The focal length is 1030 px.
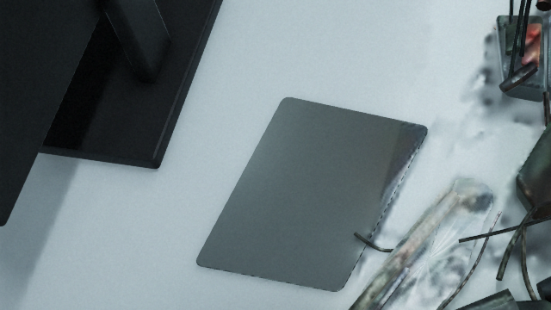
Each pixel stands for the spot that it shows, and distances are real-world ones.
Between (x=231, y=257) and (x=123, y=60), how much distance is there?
26.9 centimetres

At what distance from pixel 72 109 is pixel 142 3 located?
143 mm

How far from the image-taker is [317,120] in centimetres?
103.5

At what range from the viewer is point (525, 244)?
2.949 feet

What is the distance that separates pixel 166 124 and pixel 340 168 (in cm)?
18.6

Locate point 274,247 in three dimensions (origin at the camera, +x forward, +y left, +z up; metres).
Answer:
(0.965, 0.001, -0.087)

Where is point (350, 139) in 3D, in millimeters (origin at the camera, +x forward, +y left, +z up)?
(1015, -74, 15)

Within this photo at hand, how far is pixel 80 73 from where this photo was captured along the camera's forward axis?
1107 millimetres

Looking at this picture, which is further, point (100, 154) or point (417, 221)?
point (100, 154)

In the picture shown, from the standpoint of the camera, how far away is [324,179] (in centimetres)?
99.6

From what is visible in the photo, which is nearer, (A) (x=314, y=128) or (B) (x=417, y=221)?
(B) (x=417, y=221)

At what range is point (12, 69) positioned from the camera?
2.797ft

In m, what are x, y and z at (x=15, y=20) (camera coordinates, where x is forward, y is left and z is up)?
(0.847, 0.214, 0.111)

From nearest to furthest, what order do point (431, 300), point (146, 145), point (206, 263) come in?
point (431, 300)
point (206, 263)
point (146, 145)

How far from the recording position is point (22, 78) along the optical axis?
86.9 centimetres

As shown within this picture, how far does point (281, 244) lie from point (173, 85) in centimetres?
22.1

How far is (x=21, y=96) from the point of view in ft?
2.855

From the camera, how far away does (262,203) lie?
0.994 meters

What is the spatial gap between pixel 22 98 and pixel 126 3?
168 mm

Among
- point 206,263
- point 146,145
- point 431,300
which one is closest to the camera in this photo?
point 431,300

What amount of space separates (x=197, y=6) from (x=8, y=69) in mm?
326

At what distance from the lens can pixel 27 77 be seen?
87.7 centimetres

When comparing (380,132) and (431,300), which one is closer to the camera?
(431,300)
